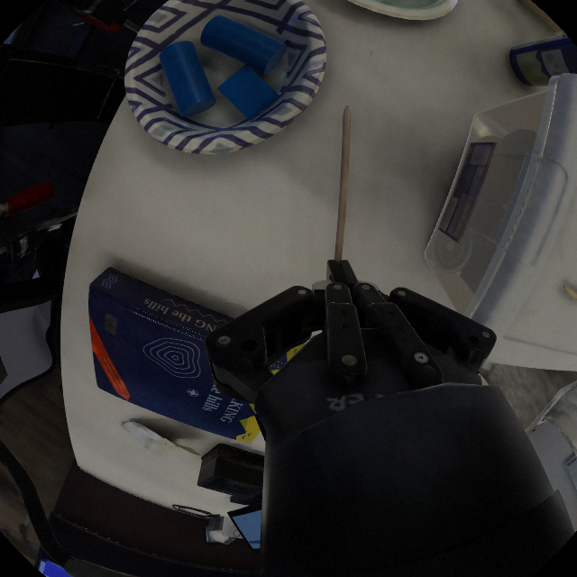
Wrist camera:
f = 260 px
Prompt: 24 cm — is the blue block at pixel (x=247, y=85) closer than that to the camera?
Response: Yes.

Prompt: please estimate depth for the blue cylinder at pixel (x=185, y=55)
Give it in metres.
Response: Approximately 0.124 m.

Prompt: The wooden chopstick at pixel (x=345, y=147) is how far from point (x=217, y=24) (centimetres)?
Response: Approximately 13.7 cm.

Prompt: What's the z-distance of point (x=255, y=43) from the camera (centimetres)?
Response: Approximately 12.2 cm.

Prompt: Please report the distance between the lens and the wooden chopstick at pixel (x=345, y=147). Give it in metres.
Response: Approximately 0.130 m.

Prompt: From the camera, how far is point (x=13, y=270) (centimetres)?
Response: Approximately 39.6 cm.

